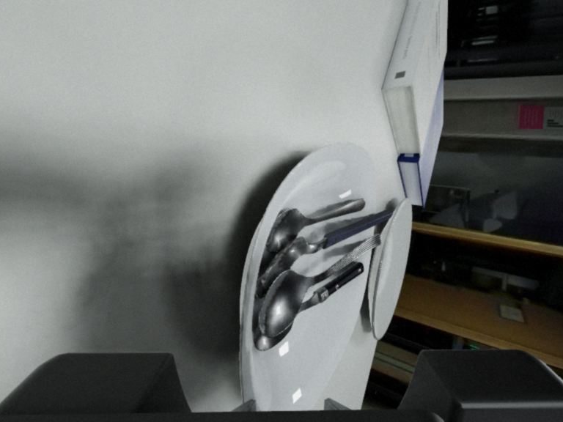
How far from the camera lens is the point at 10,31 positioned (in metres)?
0.088

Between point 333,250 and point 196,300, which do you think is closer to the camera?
point 196,300

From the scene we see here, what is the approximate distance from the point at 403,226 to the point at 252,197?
0.492 metres

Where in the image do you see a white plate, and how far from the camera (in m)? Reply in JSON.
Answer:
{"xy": [382, 283], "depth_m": 0.565}

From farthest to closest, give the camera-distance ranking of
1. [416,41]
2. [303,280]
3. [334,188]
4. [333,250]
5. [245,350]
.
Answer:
1. [416,41]
2. [333,250]
3. [334,188]
4. [303,280]
5. [245,350]

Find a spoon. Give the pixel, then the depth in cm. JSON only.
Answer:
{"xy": [286, 309], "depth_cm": 22.6}

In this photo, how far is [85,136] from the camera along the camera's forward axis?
0.354 ft

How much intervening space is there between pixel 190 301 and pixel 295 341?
136mm

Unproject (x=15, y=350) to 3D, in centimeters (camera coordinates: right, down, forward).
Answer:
(-8.6, 4.6, 10.2)

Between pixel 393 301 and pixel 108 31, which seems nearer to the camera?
pixel 108 31

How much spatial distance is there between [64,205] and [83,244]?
0.016 metres

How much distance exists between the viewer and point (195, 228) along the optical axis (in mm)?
156

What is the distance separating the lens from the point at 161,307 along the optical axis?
5.78 inches

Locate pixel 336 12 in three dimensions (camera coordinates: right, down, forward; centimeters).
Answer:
(4.7, -16.6, 24.3)

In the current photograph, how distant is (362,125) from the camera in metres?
0.339

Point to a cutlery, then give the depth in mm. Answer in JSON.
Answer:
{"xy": [319, 293], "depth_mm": 250}

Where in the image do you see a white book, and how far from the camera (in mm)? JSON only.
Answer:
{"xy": [417, 80], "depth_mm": 371}

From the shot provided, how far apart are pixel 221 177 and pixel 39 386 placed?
0.427 feet

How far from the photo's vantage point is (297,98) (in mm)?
216

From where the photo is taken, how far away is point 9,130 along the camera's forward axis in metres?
0.092

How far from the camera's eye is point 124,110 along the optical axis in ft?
0.384
